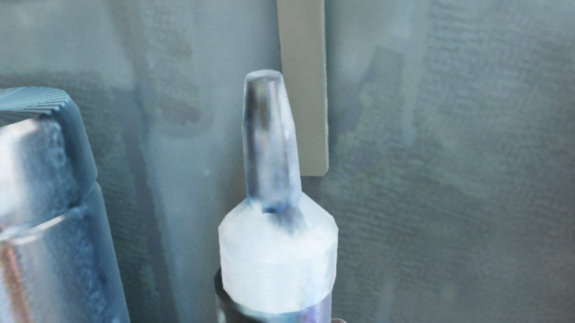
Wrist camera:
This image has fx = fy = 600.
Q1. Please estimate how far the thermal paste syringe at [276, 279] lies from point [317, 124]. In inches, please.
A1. About 2.3 inches, straight-line.

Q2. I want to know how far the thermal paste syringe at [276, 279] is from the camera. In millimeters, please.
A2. The thermal paste syringe at [276, 279] sits about 82 millimeters away.

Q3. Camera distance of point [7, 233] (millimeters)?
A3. 124 millimeters from the camera.

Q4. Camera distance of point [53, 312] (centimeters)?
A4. 13.3 centimeters from the camera.

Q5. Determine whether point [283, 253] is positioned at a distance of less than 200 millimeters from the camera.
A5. yes

